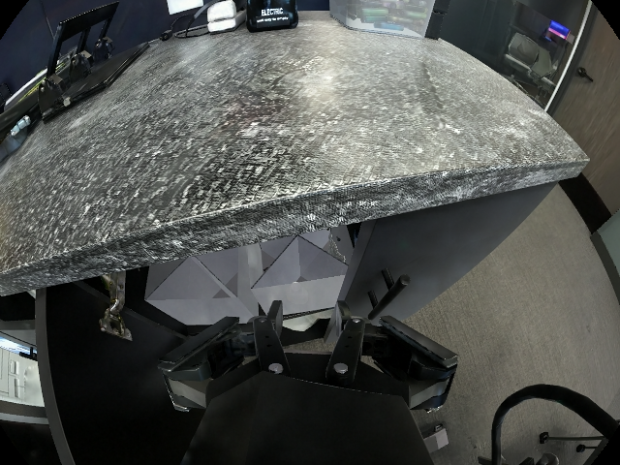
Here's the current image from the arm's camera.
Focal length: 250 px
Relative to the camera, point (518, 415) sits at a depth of 622 millimetres.
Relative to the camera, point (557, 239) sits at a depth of 1104 millimetres.
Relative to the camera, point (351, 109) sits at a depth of 162 millimetres.
